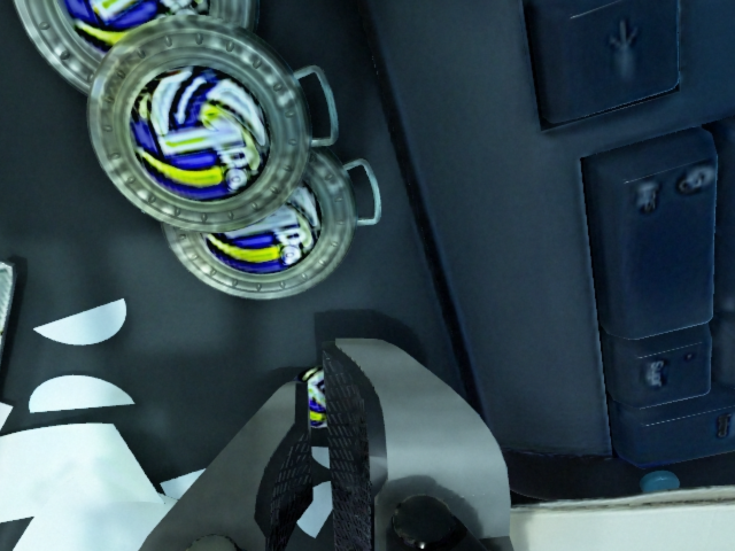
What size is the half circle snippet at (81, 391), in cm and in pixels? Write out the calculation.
Physical size ≈ 1.9 cm
Endpoints: (31, 395), (120, 388)
Size in pixels = sqrt((120 - 31)^2 + (395 - 388)^2) = 89 px
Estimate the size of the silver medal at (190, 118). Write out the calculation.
Physical size ≈ 3.6 cm
Endpoints: (95, 71), (303, 175)
Size in pixels = sqrt((303 - 95)^2 + (175 - 71)^2) = 233 px
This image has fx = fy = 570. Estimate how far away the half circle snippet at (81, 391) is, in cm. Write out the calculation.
Distance from the camera = focal length * physical size / size in pixels = 570 * 1.9 / 89 = 12.2 cm
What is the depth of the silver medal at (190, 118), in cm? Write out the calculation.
Distance from the camera = focal length * physical size / size in pixels = 570 * 3.6 / 233 = 8.8 cm
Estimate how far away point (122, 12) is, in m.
0.086
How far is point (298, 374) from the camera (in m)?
0.126
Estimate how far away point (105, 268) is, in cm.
11.2
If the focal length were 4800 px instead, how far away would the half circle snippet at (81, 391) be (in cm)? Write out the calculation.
Distance from the camera = focal length * physical size / size in pixels = 4800 * 1.9 / 89 = 102.5 cm
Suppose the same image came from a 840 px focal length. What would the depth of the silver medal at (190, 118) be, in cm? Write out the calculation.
Distance from the camera = focal length * physical size / size in pixels = 840 * 3.6 / 233 = 13.0 cm
